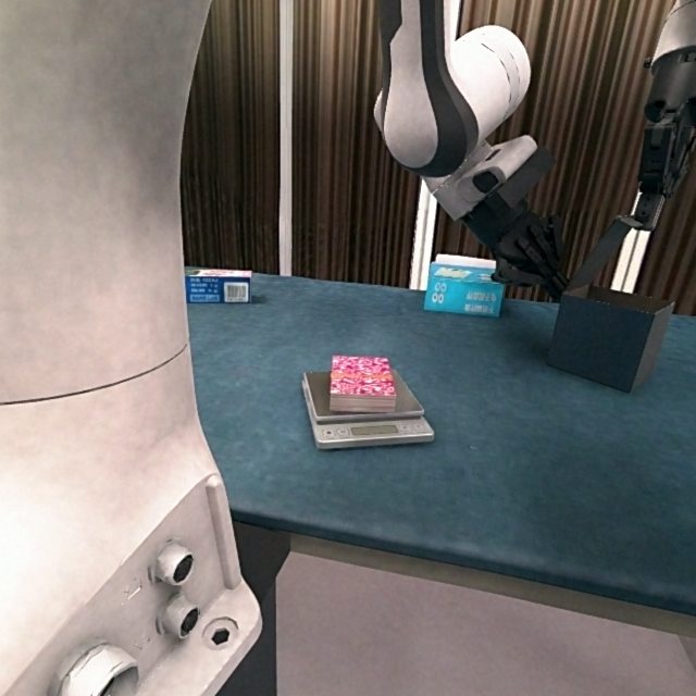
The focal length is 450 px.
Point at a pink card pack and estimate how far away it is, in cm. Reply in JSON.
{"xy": [362, 392], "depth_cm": 40.3}
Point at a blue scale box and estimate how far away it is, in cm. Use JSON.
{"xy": [468, 286], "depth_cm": 77.6}
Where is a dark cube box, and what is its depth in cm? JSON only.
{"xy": [608, 340], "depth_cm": 52.2}
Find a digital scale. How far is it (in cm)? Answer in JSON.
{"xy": [394, 423], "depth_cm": 40.9}
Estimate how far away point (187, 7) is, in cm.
13.4
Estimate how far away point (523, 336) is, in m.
0.69
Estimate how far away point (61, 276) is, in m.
0.14
